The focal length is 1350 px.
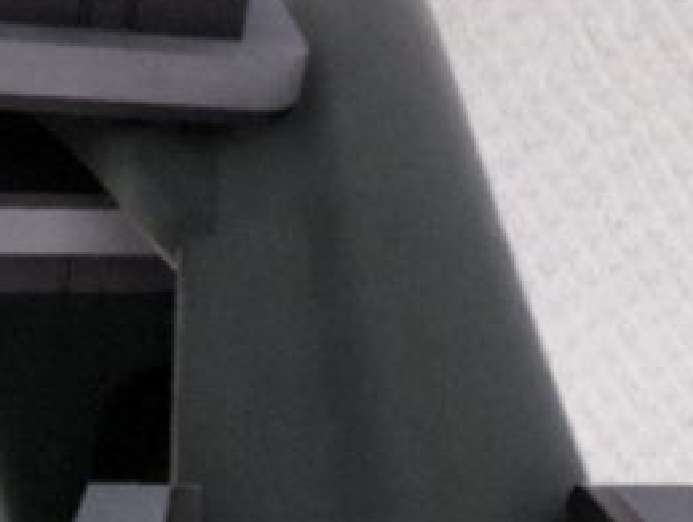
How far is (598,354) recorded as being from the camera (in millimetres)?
427

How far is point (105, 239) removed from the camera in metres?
0.13

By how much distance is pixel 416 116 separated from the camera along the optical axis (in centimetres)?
12.6

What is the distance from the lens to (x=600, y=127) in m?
0.41

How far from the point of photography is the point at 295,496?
0.09 metres

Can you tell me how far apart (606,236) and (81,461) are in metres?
0.25

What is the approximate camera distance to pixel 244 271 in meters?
0.11

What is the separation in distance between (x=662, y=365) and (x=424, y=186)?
0.33m

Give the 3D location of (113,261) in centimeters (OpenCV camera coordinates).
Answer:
(-2.3, 0.0, 13.5)

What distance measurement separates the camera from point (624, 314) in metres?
0.43

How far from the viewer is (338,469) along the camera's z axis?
0.292 ft

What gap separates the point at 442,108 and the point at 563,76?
28.3cm

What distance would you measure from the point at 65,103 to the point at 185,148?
0.01 metres

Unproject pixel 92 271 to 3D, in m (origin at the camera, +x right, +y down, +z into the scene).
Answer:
(-0.026, 0.001, 0.135)

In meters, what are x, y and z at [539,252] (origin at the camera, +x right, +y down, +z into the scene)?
(0.058, -0.002, 0.416)

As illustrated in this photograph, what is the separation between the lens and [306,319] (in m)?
0.10
